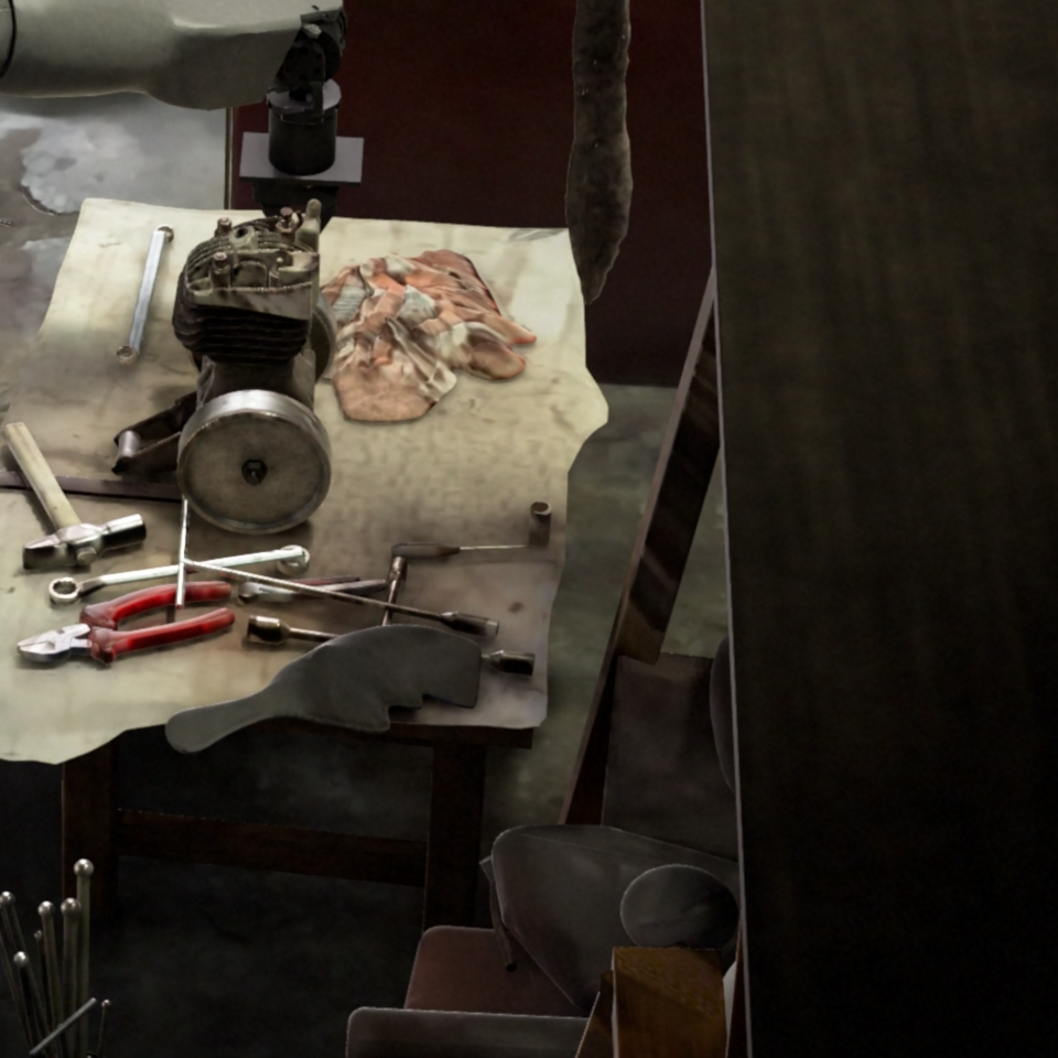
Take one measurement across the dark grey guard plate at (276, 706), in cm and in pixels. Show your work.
True span ~ 26.6 cm
Opposite edges: (166, 736), (481, 652)
Span in pixels = sqrt((481 - 166)**2 + (736 - 652)**2) = 326 px
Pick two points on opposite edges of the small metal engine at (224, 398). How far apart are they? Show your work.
True span ~ 24.7 cm
Opposite edges: (219, 526), (231, 231)
Span in pixels = sqrt((231 - 219)**2 + (526 - 231)**2) = 295 px
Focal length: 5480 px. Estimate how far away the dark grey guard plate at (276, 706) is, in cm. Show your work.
Distance = focal length * true span / span in pixels = 5480 * 26.6 / 326 = 447.1 cm
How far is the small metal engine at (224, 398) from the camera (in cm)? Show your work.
Distance = focal length * true span / span in pixels = 5480 * 24.7 / 295 = 458.8 cm
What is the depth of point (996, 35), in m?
3.66
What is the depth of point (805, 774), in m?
3.06
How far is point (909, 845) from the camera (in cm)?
301.7
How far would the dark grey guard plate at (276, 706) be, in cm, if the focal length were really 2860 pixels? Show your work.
Distance = focal length * true span / span in pixels = 2860 * 26.6 / 326 = 233.4 cm
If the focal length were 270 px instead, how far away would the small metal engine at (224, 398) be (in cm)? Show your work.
Distance = focal length * true span / span in pixels = 270 * 24.7 / 295 = 22.6 cm
